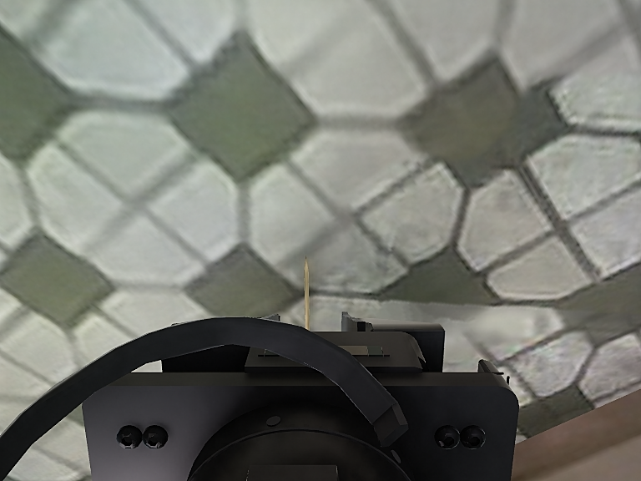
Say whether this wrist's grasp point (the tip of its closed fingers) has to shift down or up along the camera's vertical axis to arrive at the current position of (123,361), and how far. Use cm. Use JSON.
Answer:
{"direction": "up", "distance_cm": 1.9}

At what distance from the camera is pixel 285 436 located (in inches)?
3.93

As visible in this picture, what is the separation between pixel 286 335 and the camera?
0.326 ft

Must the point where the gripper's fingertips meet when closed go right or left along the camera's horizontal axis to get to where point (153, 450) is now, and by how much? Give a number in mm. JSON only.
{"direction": "left", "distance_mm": 36}

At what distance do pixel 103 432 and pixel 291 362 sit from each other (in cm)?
4.7

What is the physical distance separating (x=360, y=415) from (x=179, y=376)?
0.044m

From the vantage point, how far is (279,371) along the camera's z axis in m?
0.117

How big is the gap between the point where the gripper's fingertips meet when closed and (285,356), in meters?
0.114

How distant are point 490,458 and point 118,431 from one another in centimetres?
8.9

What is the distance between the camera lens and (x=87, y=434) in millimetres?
114

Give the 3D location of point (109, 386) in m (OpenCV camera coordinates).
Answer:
(-0.049, 0.034, 0.111)

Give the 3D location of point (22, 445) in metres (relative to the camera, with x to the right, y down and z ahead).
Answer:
(-0.045, 0.031, 0.073)

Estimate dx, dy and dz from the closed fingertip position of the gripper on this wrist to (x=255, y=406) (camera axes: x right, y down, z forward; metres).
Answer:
(-0.011, -0.001, -0.103)

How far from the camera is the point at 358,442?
0.102 metres

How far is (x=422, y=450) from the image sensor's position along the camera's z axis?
11.5 centimetres

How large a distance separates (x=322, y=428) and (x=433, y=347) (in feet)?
0.159

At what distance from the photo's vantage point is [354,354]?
0.121 m

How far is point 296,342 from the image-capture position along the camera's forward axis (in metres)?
0.100

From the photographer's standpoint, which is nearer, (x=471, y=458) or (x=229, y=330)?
(x=229, y=330)

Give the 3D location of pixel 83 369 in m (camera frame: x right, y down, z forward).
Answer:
(-0.039, 0.021, 0.080)

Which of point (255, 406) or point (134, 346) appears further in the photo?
point (255, 406)

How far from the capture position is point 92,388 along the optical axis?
0.268 ft

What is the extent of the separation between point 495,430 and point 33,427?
0.313 ft

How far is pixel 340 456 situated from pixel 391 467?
1.4cm
